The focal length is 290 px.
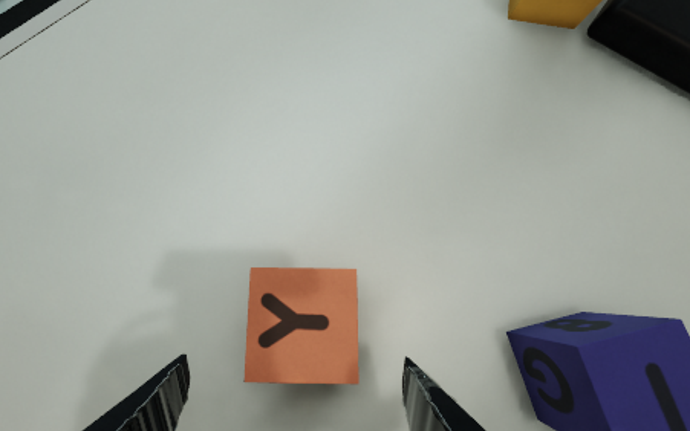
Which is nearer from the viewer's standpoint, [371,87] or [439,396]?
[439,396]

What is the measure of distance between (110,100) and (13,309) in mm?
151

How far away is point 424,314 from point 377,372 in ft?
0.147

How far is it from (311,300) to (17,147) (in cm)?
23.4

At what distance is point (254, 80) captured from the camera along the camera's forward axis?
8.33 inches

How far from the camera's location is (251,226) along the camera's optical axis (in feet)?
0.601

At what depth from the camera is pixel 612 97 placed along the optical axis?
0.775ft

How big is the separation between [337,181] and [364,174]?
1.9 cm

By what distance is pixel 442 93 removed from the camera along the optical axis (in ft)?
0.734

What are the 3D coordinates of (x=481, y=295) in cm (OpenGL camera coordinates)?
(8.0, -5.1, -18.8)

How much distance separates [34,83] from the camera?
0.633ft

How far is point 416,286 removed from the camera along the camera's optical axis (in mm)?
185

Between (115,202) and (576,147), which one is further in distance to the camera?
(576,147)

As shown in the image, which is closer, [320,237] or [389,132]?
[320,237]

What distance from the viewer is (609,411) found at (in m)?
0.131

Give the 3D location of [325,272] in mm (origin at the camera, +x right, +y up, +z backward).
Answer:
(-11, -27, -132)

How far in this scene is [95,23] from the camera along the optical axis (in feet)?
0.691
